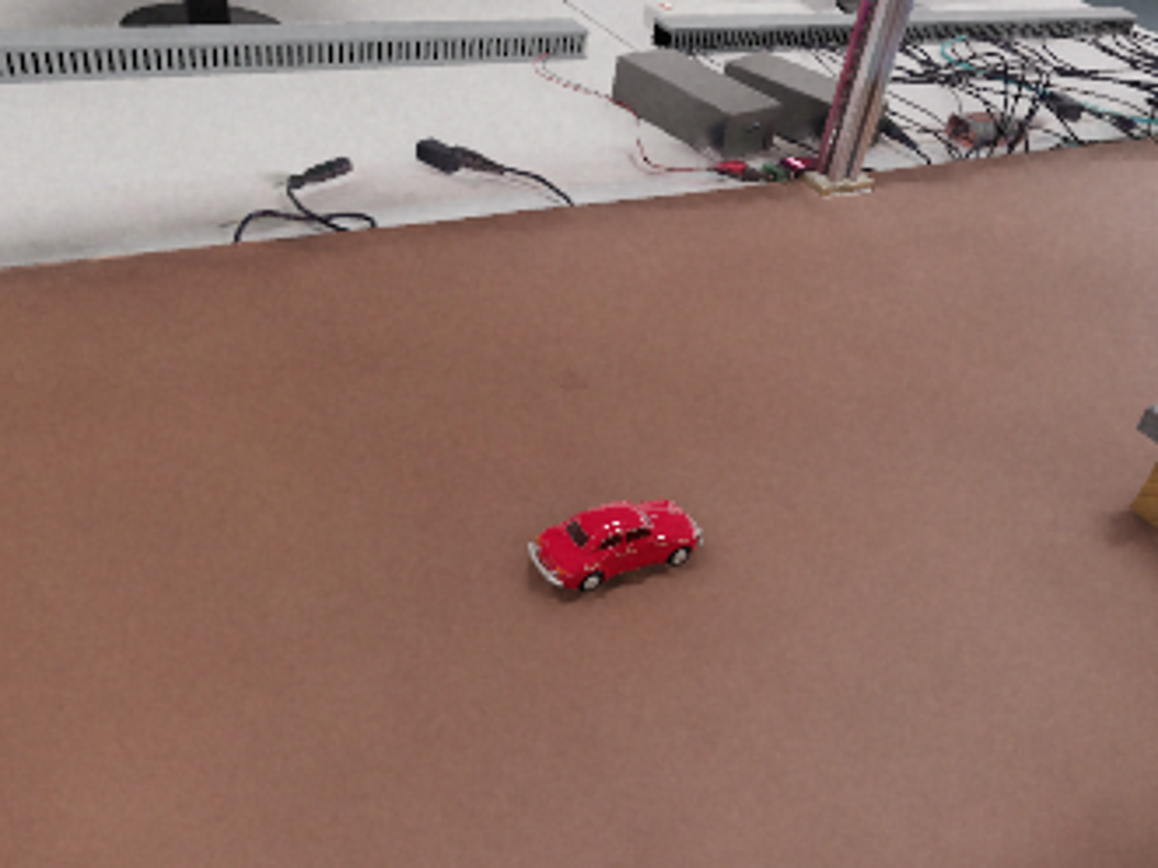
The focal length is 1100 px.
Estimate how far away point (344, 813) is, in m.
0.570
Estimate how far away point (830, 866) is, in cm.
59.1
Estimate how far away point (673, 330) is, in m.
0.994
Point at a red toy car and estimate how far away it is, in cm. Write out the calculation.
Position in the image: (596, 530)
Endpoints: (604, 504), (623, 570)
Apparent size = √((623 − 604)² + (570 − 504)²) = 69 px
Actual size ≈ 4.6 cm
Distance = focal length × actual size / apparent size = 1100 × 4.6 / 69 = 73.3 cm
